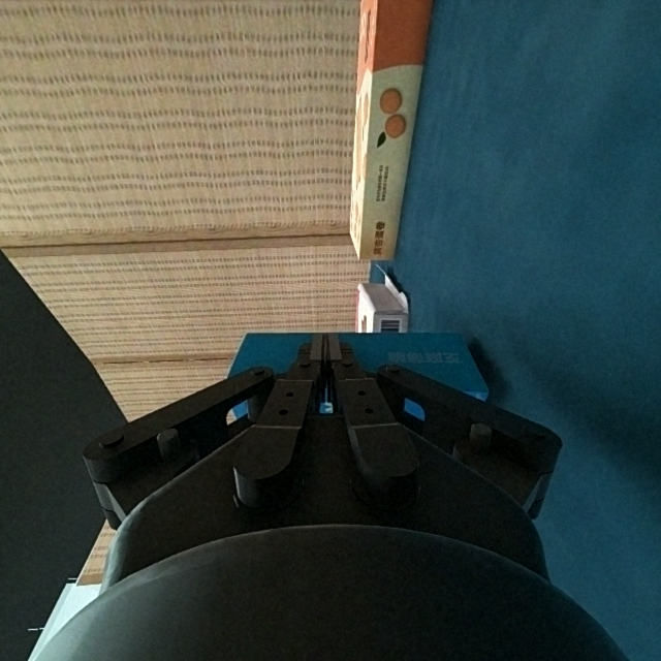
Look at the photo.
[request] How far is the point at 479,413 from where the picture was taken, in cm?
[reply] About 8.2 centimetres.
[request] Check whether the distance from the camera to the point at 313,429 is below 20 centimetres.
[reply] Yep.
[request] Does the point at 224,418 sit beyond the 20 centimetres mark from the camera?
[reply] Nope.
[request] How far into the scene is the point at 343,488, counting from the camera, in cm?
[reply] About 5.9 centimetres.
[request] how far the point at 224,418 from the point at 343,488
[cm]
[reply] About 5.0 centimetres.
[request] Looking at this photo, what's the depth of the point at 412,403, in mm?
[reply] About 148 millimetres.
